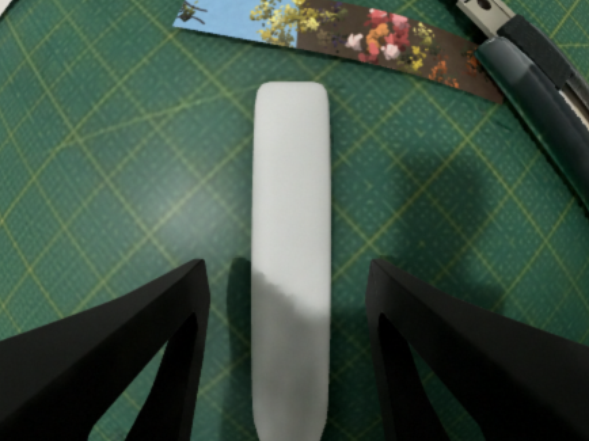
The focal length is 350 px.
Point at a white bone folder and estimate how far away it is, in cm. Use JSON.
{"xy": [296, 121], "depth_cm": 10.6}
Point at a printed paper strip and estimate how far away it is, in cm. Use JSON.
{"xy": [396, 49], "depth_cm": 11.1}
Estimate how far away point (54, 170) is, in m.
0.112
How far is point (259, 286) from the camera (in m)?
0.102
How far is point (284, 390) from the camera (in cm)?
9.8
